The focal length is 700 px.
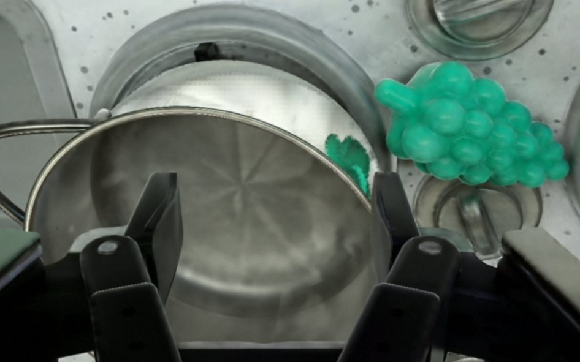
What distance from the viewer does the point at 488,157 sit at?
254 mm

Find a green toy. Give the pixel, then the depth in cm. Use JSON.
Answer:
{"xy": [460, 110], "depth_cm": 24.2}

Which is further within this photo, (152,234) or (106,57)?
(106,57)

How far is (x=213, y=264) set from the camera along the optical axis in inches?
12.42

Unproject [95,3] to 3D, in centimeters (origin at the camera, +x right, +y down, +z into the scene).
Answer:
(-7.9, -7.2, 28.1)

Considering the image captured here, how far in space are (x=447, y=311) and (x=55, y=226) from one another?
0.17 m

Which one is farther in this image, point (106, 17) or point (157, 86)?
point (106, 17)

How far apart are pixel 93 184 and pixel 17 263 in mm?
155

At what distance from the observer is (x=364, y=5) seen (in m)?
0.26

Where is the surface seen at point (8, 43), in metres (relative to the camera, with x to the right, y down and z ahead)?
(-0.150, -0.073, 0.372)

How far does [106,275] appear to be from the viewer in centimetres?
13.4

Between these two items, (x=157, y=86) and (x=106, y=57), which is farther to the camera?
(x=106, y=57)

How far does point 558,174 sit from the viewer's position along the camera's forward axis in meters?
0.27

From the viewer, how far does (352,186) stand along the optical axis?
0.21 metres

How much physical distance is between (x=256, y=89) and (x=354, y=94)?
0.175ft

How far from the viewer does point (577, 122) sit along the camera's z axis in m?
0.27

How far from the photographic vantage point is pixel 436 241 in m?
0.14

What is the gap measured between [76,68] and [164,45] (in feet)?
0.16
